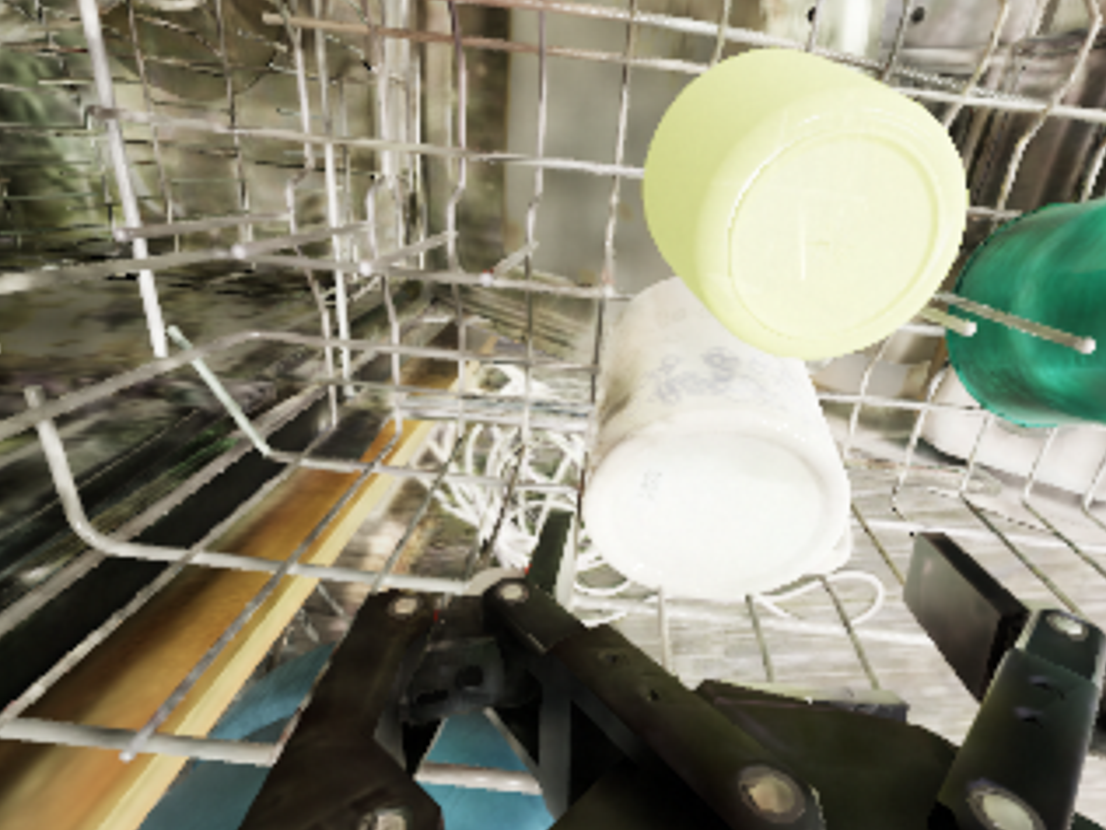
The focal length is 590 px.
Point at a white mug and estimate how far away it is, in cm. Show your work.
Location: (715, 464)
Endpoints: (592, 437), (832, 437)
Apparent span = 832 - 592 = 240 px
True span ~ 7.0 cm
Depth = focal length * true span / apparent span = 590 * 7.0 / 240 = 17.2 cm
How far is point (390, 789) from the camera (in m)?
0.07
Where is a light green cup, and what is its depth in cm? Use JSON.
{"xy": [785, 194], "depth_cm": 12.2}
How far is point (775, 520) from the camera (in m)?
0.18
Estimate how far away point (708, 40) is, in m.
0.40
